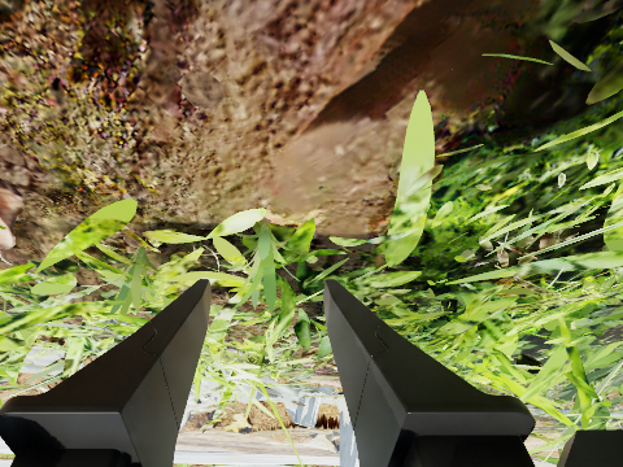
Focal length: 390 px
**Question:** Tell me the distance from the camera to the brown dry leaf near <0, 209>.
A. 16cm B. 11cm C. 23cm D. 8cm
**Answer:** A

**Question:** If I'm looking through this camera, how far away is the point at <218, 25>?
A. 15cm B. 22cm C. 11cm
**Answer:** C

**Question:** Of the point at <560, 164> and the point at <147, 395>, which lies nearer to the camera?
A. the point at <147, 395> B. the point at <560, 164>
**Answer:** A

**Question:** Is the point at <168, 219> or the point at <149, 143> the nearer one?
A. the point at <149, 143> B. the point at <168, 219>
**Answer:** A

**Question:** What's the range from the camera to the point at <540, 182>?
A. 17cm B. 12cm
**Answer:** A

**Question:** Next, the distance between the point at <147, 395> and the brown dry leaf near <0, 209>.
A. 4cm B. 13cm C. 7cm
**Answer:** B

